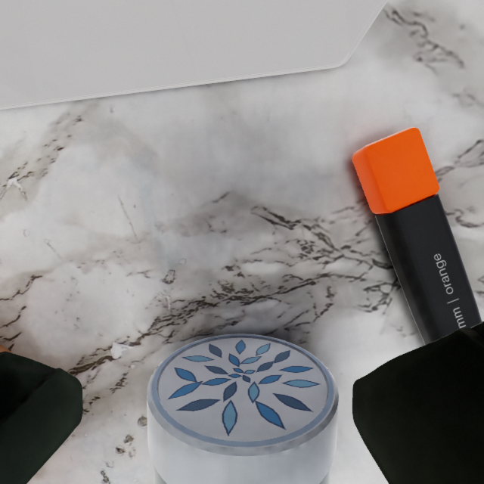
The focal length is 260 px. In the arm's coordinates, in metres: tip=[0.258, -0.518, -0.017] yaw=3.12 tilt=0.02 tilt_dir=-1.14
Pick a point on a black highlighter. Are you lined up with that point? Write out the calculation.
Black highlighter: pixel (428, 243)
Spot straight below the gripper: (226, 325)
Gap right in the picture ≈ 0.083 m
Gap up in the picture ≈ 0.040 m
Picture right, in the arm's axes = (cos(yaw), sin(yaw)) = (cos(3.12), sin(3.12)) = (-1.000, 0.022)
Picture up, in the arm's axes = (-sin(yaw), cos(yaw)) = (-0.022, -1.000)
Move = gap right × picture right + gap up × picture up = 0.083 × (-1.000, 0.022) + 0.040 × (-0.022, -1.000) = (-0.084, -0.038) m
Target = tip + move = (0.258, -0.518) + (-0.084, -0.038) = (0.174, -0.556) m
Length of the move = √((-0.084)² + (-0.038)²) = 0.092 m
Lined up (within 0.02 m)? 0.092 ≥ 0.02, so no
